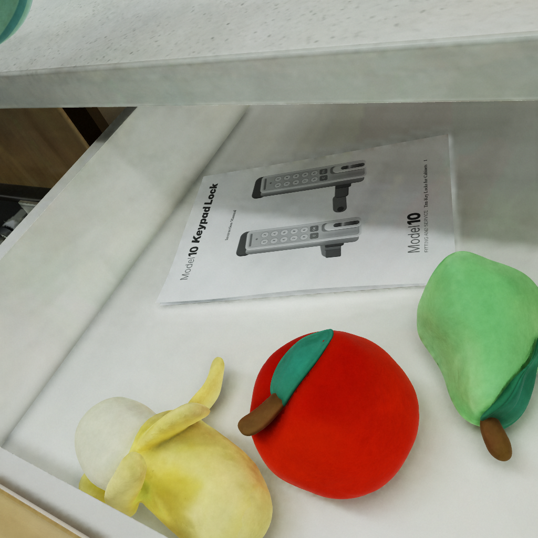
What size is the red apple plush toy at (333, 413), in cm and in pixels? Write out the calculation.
True span ~ 7.9 cm
Edge pixels: (255, 381), (412, 446)
Apparent span = sqrt((412 - 255)**2 + (446 - 381)**2) = 170 px
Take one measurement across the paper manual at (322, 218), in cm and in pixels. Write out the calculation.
True span ~ 21.1 cm
Edge pixels: (184, 229), (452, 208)
Apparent span = sqrt((452 - 184)**2 + (229 - 208)**2) = 269 px
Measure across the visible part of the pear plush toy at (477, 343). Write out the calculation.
True span ~ 8.0 cm
Edge pixels: (477, 254), (477, 425)
Apparent span = 425 - 254 = 171 px
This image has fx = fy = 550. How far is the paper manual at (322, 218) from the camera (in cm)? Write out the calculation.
Depth = focal length * true span / apparent span = 550 * 21.1 / 269 = 43.1 cm
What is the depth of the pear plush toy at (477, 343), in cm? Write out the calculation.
Depth = focal length * true span / apparent span = 550 * 8.0 / 171 = 25.7 cm
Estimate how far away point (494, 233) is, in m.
0.35
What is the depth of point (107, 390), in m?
0.38
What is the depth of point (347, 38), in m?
0.25
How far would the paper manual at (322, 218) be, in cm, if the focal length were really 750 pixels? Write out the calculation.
Depth = focal length * true span / apparent span = 750 * 21.1 / 269 = 58.8 cm
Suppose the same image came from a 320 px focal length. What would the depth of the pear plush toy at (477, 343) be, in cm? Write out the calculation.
Depth = focal length * true span / apparent span = 320 * 8.0 / 171 = 15.0 cm
